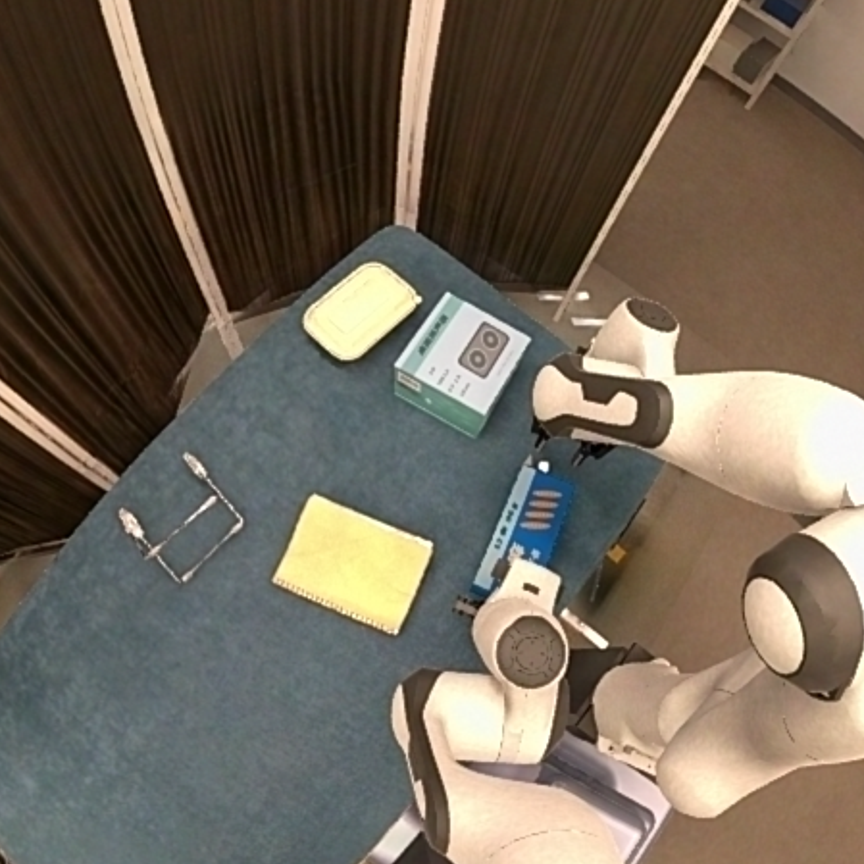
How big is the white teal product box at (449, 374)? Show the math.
Actual size ~ 19.5 cm
Edges: (428, 413), (485, 313)
Size in the image = sqrt((485 - 428)**2 + (413 - 313)**2) = 115 px
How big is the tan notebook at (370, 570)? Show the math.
Actual size ~ 20.6 cm
Edges: (292, 537), (415, 589)
Size in the image = sqrt((415 - 292)**2 + (589 - 537)**2) = 134 px
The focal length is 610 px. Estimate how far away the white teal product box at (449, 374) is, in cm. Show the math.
Distance from the camera = focal length * actual size / size in the image = 610 * 19.5 / 115 = 103.4 cm
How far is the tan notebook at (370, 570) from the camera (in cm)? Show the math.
Distance from the camera = focal length * actual size / size in the image = 610 * 20.6 / 134 = 93.8 cm
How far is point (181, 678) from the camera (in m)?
0.820
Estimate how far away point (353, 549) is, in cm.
91.0
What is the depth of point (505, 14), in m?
0.895
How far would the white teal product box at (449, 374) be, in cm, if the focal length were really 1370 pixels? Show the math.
Distance from the camera = focal length * actual size / size in the image = 1370 * 19.5 / 115 = 232.3 cm
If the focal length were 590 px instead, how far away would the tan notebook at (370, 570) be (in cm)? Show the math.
Distance from the camera = focal length * actual size / size in the image = 590 * 20.6 / 134 = 90.7 cm
